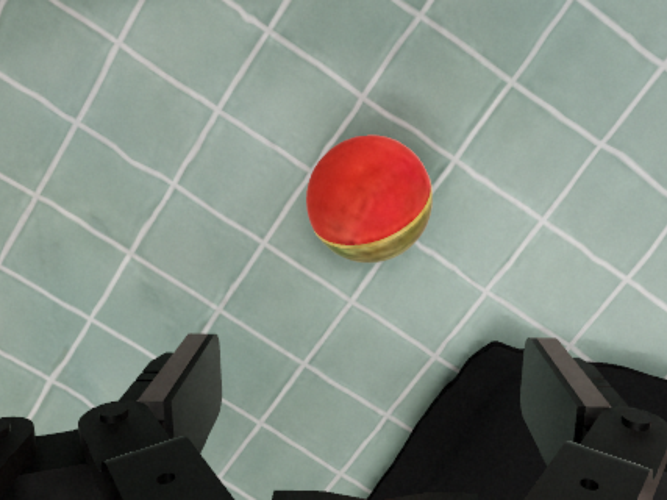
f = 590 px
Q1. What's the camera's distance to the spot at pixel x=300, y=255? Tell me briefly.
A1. From the lens, the spot at pixel x=300, y=255 is about 259 mm away.

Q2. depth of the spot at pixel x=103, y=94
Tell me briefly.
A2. The camera sees the spot at pixel x=103, y=94 at a depth of 247 mm.

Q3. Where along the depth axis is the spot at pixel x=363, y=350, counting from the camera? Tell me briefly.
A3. Looking through the camera, the spot at pixel x=363, y=350 is about 267 mm away.

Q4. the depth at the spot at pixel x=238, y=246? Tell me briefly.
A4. From where the picture was taken, the spot at pixel x=238, y=246 is about 260 mm away.

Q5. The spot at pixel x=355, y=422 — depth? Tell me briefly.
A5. The z-distance from the camera to the spot at pixel x=355, y=422 is 277 mm.

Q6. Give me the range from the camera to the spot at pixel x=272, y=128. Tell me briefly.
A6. The spot at pixel x=272, y=128 appears at a camera distance of 246 mm.

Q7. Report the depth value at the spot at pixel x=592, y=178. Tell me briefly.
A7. Measured from the camera, the spot at pixel x=592, y=178 is 242 mm away.

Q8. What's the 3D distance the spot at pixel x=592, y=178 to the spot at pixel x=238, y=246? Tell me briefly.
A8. From the spot at pixel x=592, y=178 to the spot at pixel x=238, y=246 it is 154 mm.

